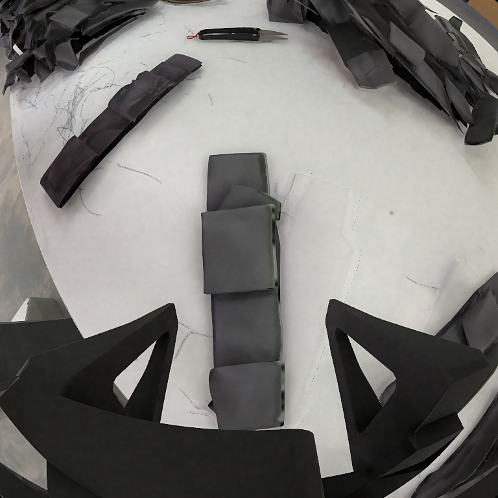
Query: Side offset from my fingertips to the black thread snips near (244, 33)? In centimetres, please.
Result: Left 0.7 centimeters
Query: What planar move lines the claw up with the spot at pixel (115, 320), no forward motion? In centimetres, please.
Result: Left 10.2 centimeters, down 3.8 centimeters
Query: What is the remaining forward travel for the fingers to reach the black thread snips near (244, 33)? In centimetres, please.
Result: ~19.4 centimeters
Query: The spot at pixel (298, 16), left of the hand or right of it?
Result: Right
Query: To aim at the spot at pixel (462, 321), where should the TCP go, across and up or down? In centimetres, please.
Result: Right 17.9 centimeters, down 3.8 centimeters
